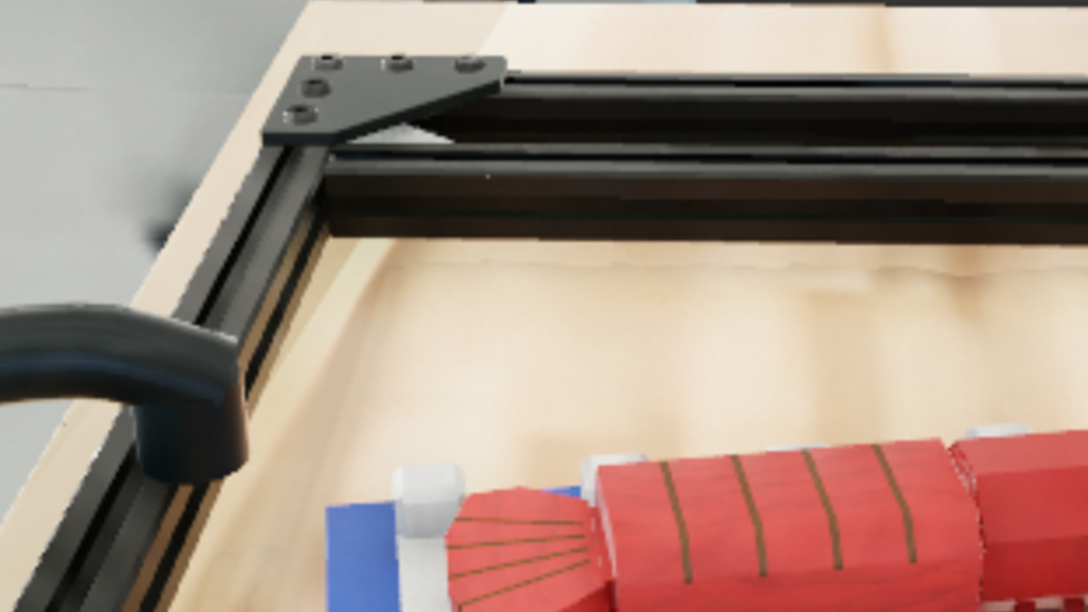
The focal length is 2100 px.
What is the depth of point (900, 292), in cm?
52.3
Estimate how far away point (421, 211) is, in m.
0.551
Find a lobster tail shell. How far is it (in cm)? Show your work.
Location: (753, 536)
Edge pixels: (612, 563), (978, 530)
Size in pixels = √((978 - 612)² + (563 - 530)²) = 367 px
True size ≈ 6.4 cm
Depth = focal length · true size / size in pixels = 2100 · 6.4 / 367 = 36.6 cm
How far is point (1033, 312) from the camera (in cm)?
51.2
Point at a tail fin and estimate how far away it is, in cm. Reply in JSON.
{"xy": [557, 554], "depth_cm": 36.8}
